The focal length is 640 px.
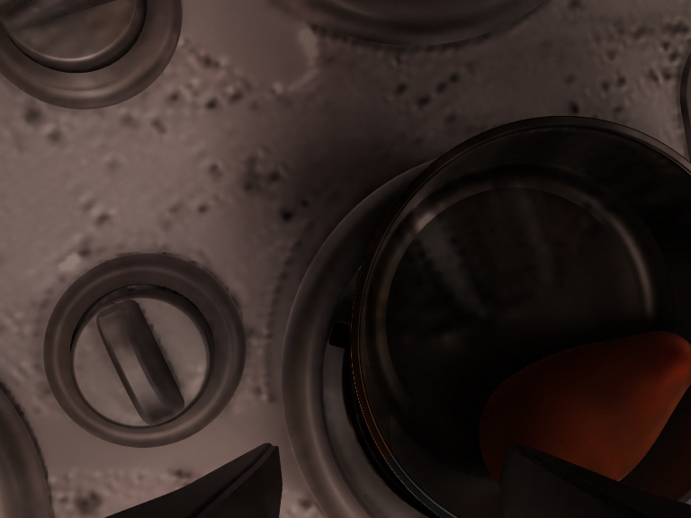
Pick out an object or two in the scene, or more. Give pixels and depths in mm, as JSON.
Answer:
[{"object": "stove knob", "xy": [162, 352], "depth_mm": 169}]

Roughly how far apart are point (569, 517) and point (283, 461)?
0.389ft

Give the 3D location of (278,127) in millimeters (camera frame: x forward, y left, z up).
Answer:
(183, 19, 38)

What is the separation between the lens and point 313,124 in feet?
0.603

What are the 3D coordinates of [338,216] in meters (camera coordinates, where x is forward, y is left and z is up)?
(0.185, 0.002, 0.012)

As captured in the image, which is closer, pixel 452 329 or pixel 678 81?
pixel 452 329

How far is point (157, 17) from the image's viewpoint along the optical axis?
0.567 ft

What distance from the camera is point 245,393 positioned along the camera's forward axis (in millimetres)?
184

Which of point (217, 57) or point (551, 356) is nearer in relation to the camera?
point (551, 356)

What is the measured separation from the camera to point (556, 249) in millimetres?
172

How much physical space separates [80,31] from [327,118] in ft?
0.223

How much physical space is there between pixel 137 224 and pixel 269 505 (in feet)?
0.339

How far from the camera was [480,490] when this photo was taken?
15.9 centimetres

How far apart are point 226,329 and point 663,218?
119mm

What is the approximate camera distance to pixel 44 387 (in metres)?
0.177

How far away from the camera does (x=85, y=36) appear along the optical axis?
16.5 centimetres

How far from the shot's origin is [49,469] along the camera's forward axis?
178 millimetres
